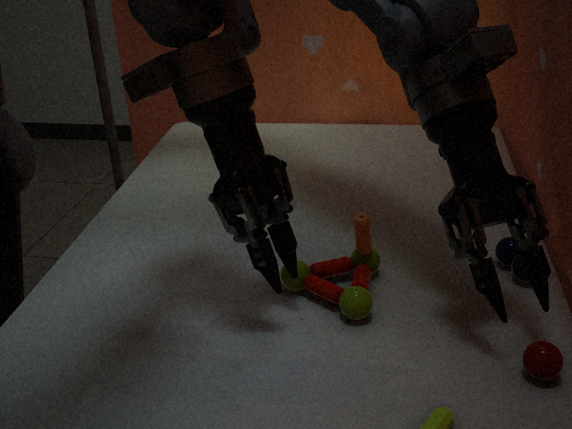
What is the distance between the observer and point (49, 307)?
0.728 meters

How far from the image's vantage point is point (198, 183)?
1004mm

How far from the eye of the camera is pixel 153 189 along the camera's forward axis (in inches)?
38.99

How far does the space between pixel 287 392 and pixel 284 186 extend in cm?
20.2

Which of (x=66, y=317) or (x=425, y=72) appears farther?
(x=66, y=317)

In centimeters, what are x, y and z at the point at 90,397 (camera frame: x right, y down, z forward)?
(-17.7, 16.6, 60.0)

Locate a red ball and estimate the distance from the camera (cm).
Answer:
[550, 364], 57.7 cm

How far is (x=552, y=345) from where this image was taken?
58.8 centimetres

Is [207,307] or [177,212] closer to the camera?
[207,307]

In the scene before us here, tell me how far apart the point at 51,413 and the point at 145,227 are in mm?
341

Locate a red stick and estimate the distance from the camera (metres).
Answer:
[338, 264], 0.740 metres

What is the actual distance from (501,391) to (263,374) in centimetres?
21.5

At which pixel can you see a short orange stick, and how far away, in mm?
(362,248), 730 mm

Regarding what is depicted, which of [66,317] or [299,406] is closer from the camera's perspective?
[299,406]

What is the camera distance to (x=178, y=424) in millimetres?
566

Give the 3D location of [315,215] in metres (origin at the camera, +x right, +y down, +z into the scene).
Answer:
(0.039, 0.002, 0.896)

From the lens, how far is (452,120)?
617 mm

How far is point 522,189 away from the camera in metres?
0.620

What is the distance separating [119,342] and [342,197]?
40.0 cm

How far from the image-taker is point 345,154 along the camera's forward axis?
3.557ft

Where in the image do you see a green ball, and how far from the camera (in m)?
[357,297], 0.668 m
